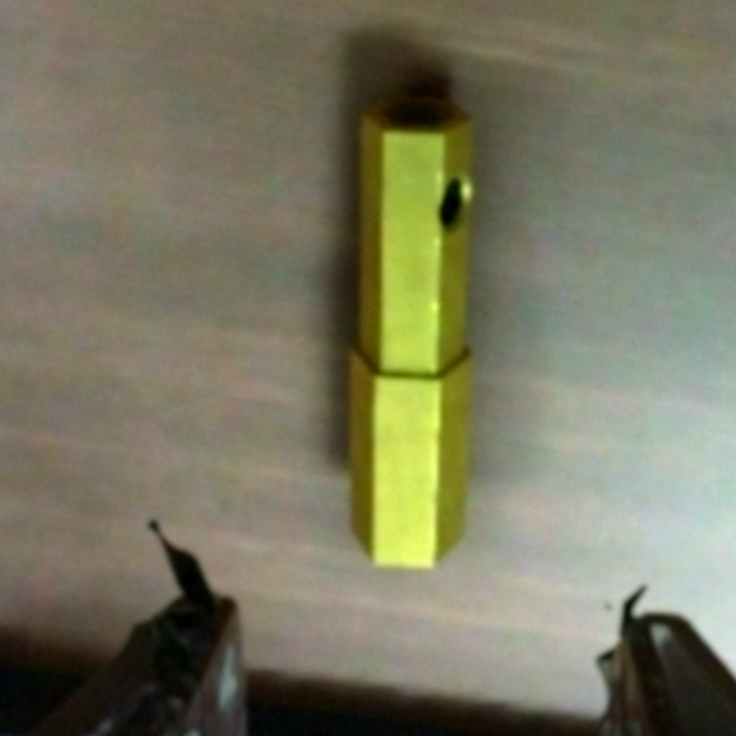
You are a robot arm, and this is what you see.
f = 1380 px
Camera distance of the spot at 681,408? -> I'd say 0.262 metres.
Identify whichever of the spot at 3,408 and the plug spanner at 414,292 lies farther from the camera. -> The spot at 3,408 is the more distant one.
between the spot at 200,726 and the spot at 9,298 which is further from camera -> The spot at 9,298, I'd say.
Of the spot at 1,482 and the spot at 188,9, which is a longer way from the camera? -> The spot at 1,482.
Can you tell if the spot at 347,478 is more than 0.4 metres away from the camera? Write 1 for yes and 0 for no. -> 0
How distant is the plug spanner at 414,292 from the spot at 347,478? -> About 0.058 metres apart.
